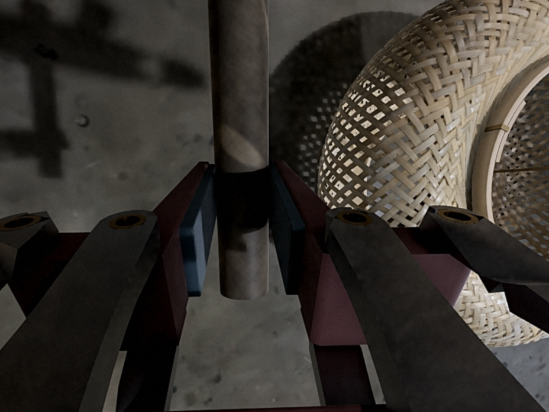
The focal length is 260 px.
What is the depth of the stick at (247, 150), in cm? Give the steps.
Physical size ≈ 2.1 cm
Opposite edges: (214, 150), (268, 150)
Size in the image = 268 - 214 = 54 px
Depth = focal length × physical size / size in the image = 260 × 2.1 / 54 = 10.1 cm
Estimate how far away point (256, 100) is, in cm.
9.3
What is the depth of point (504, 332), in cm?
28.4
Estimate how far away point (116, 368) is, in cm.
39.3
